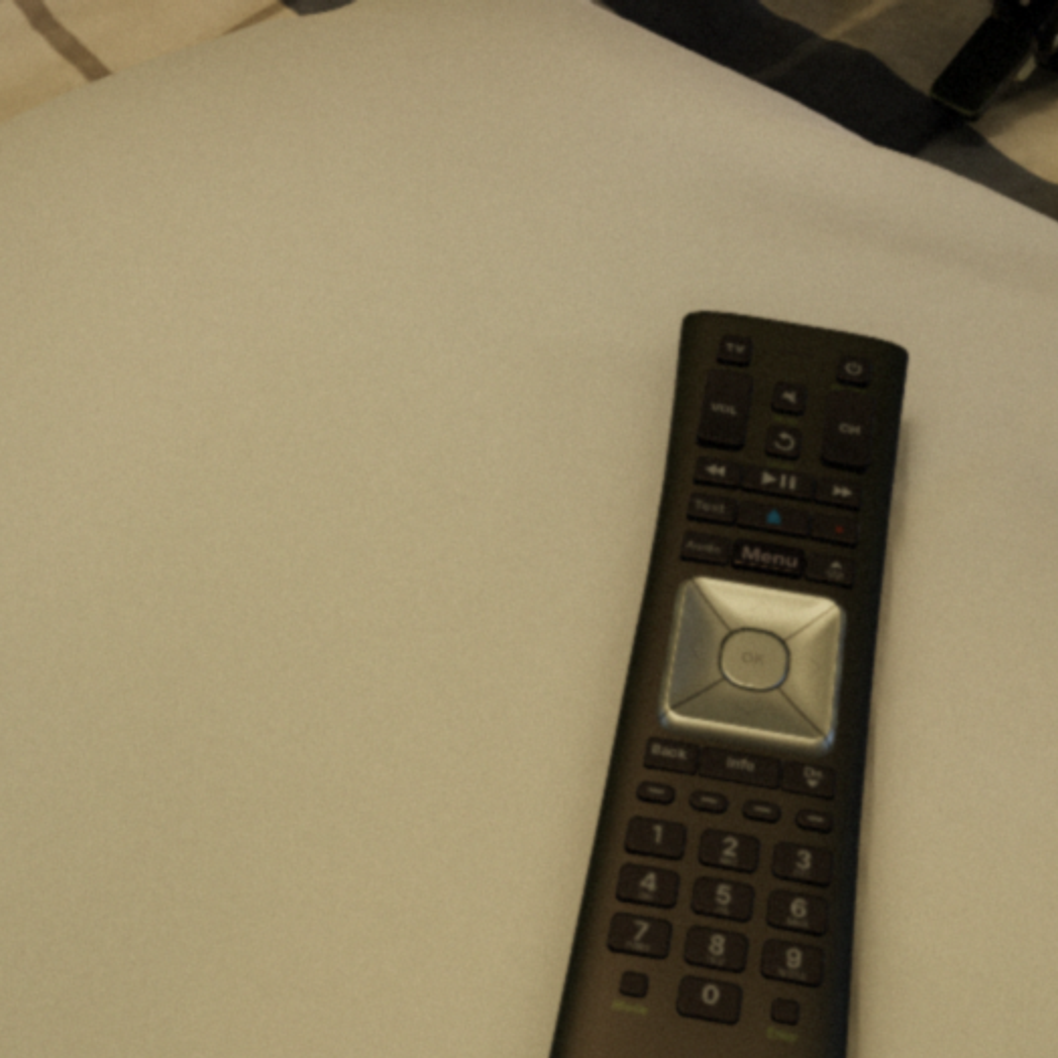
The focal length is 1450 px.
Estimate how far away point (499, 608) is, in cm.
30.8
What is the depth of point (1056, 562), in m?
0.33
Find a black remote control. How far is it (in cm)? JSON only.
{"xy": [776, 479], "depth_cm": 30.0}
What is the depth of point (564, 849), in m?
0.28
